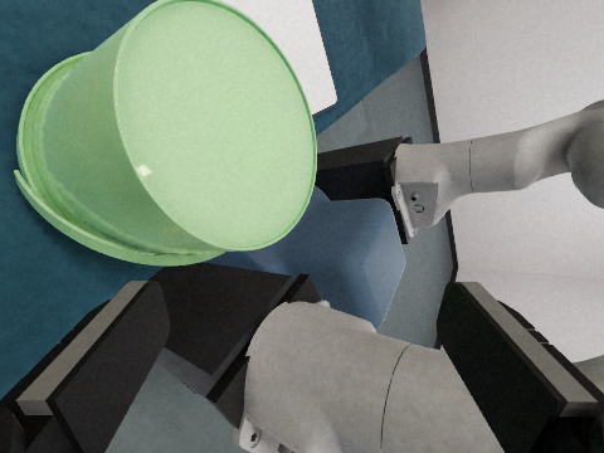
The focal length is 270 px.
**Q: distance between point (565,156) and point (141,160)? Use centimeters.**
65.6 centimeters

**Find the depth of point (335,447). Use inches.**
8.9 inches

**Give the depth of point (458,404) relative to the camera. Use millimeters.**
185 millimeters

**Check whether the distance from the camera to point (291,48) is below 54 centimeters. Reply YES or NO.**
YES

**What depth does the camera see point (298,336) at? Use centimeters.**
27.5 centimeters

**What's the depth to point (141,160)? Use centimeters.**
10.1 centimeters

